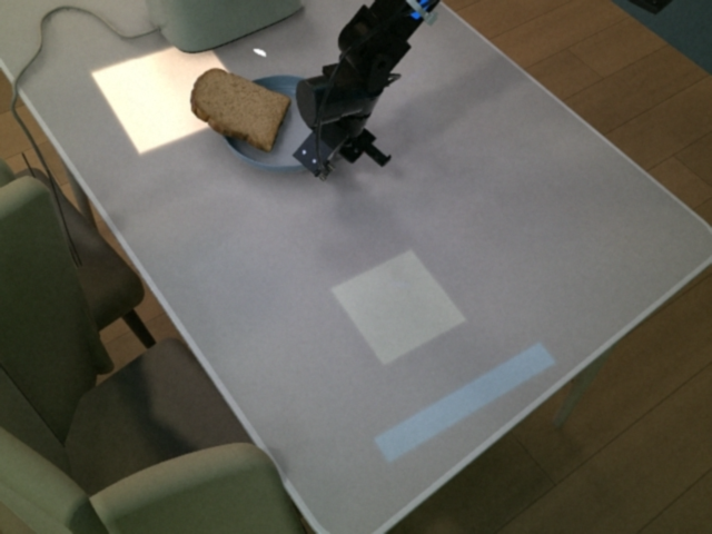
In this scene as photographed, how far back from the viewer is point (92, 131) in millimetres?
1219

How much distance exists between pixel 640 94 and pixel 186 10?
67.28 inches

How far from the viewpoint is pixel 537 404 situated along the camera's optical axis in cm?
98.7

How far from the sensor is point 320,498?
903mm

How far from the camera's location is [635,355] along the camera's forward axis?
74.31 inches

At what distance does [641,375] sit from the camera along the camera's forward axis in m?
1.856

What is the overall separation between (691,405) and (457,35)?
1.089 metres

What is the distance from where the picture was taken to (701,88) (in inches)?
96.93

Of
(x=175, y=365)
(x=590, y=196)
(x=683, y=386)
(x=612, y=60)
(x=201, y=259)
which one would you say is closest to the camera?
(x=201, y=259)

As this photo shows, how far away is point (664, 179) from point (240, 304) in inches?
64.55

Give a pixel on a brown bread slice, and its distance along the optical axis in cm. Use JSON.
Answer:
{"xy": [260, 115], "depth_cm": 120.5}

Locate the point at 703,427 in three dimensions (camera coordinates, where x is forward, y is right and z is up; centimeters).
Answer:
(178.6, 84.2, -38.9)

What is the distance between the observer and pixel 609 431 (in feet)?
5.805

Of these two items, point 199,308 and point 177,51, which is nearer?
point 199,308

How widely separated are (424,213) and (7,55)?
79.8 cm

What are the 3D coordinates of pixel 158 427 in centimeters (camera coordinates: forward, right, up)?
(121.3, -32.5, -26.4)

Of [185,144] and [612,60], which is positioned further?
[612,60]

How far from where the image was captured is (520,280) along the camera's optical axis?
1.095m
